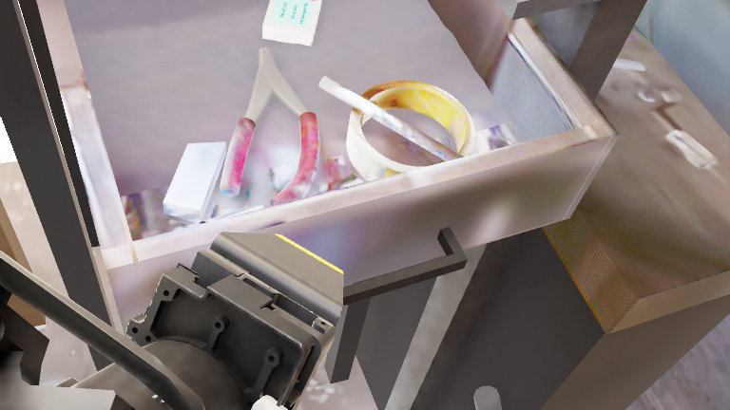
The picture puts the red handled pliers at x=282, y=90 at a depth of 51.1 centimeters.
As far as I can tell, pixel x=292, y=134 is 49.9 centimeters from the camera.
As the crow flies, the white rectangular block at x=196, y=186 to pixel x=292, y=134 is 8.1 centimeters.
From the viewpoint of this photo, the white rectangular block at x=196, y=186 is 44.9 centimeters away.
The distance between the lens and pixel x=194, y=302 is 27.0 centimeters.
